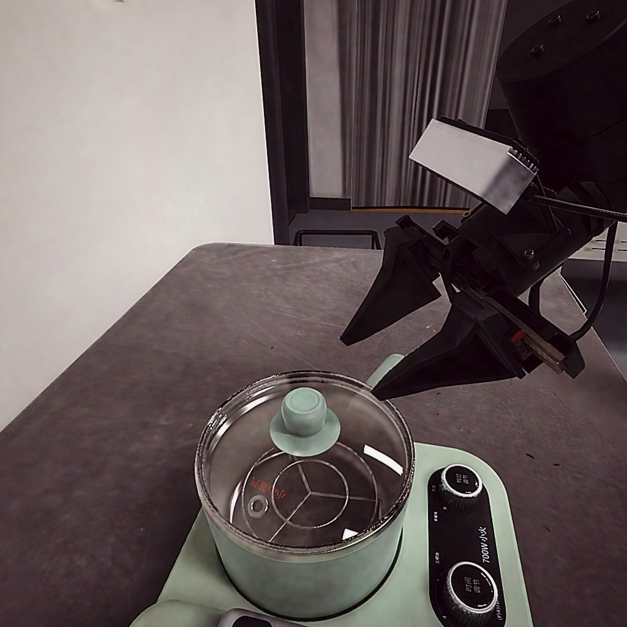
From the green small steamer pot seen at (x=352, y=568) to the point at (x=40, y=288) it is 53.4 cm.
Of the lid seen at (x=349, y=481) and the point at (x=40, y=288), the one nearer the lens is the lid seen at (x=349, y=481).
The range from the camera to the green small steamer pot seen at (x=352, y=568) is 25.7 cm.
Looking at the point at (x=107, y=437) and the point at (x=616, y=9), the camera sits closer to the point at (x=616, y=9).
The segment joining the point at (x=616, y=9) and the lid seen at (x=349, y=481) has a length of 27.7 cm.
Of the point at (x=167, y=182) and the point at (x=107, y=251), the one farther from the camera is the point at (x=167, y=182).
